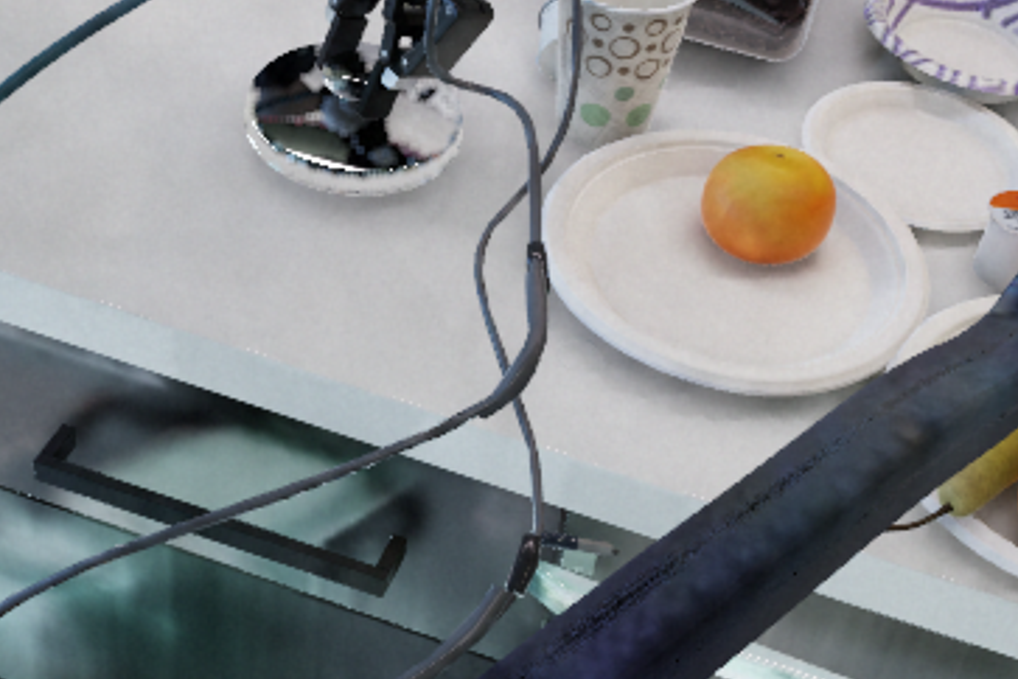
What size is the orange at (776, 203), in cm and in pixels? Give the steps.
Actual span ≈ 7.6 cm
Edge pixels: (701, 203), (835, 203)
Span in the image = 835 - 701 = 134 px
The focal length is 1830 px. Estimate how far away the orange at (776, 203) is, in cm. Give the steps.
Depth = focal length × actual span / span in the image = 1830 × 7.6 / 134 = 103.8 cm
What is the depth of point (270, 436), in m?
1.01
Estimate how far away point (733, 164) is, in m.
1.05
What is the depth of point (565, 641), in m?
0.36
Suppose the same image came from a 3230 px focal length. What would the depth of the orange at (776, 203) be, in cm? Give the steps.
Depth = focal length × actual span / span in the image = 3230 × 7.6 / 134 = 183.2 cm
